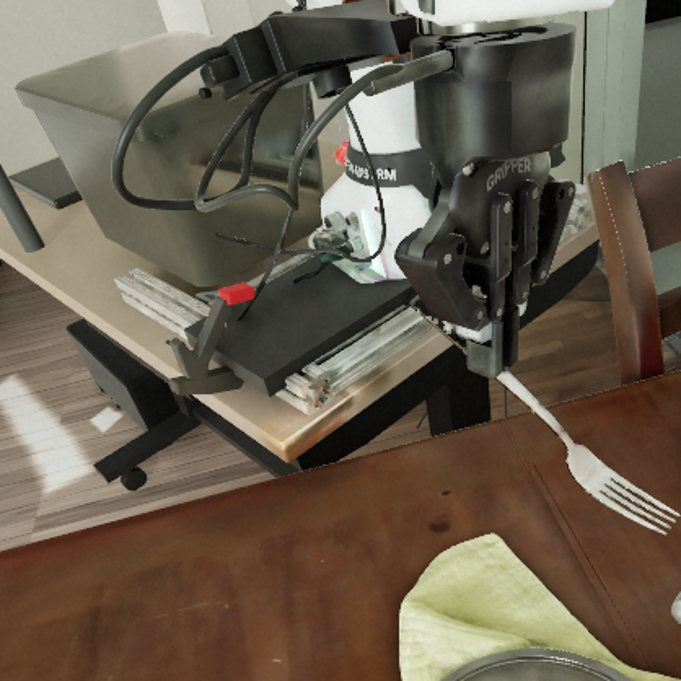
Distance from pixel (x=114, y=302) to the fork at (x=588, y=474)? Tell me briefly.
Answer:
About 81.0 cm apart.
Estimate depth: the fork at (x=588, y=474). Answer in a sentence.
Answer:
I'd say 38.8 cm.
is pixel (x=238, y=437) further away than 300 cm from cam
Answer:
No
Please estimate how far pixel (x=315, y=77) lies from pixel (x=232, y=59). Tell me briefly.
Answer:
roughly 5.0 cm
From where this photo was taken, how far away is pixel (x=232, y=59)? Tell me briefly.
Answer:
Approximately 33.5 cm.
For my depth test, please say which of pixel (x=315, y=77) and pixel (x=114, y=302) is the farther object. Answer in a sentence.
Answer:
Pixel (x=114, y=302) lies farther out.
Please verify whether the lens is less than 170 cm from pixel (x=264, y=302).
Answer:
Yes
distance from pixel (x=183, y=644) to pixel (x=264, y=302)? Answer in a sentence.
Answer:
I get 42.4 cm.
